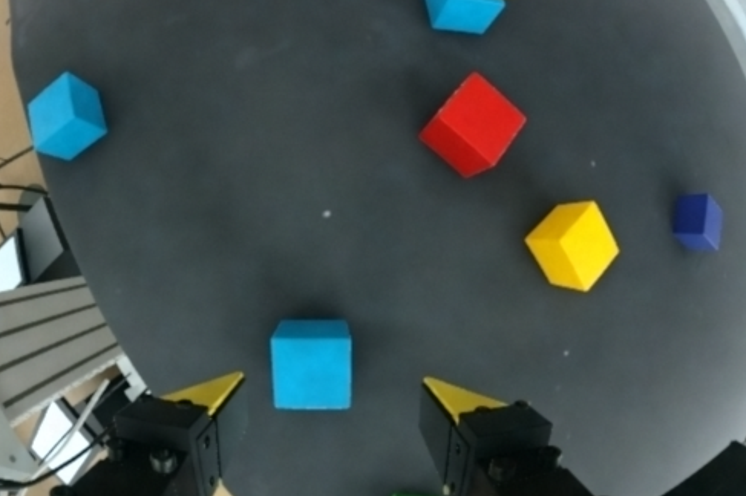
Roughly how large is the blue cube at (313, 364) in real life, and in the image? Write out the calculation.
True size ~ 3.0 cm
Endpoints: (273, 364), (350, 364)
Size in the image = 350 - 273 = 77 px
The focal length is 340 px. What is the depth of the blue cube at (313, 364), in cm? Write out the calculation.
Depth = focal length * true size / size in the image = 340 * 3.0 / 77 = 13.2 cm
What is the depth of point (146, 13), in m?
0.139
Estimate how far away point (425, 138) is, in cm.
14.6
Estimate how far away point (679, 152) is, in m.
0.155
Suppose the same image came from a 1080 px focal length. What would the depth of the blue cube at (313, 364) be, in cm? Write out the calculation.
Depth = focal length * true size / size in the image = 1080 * 3.0 / 77 = 42.1 cm
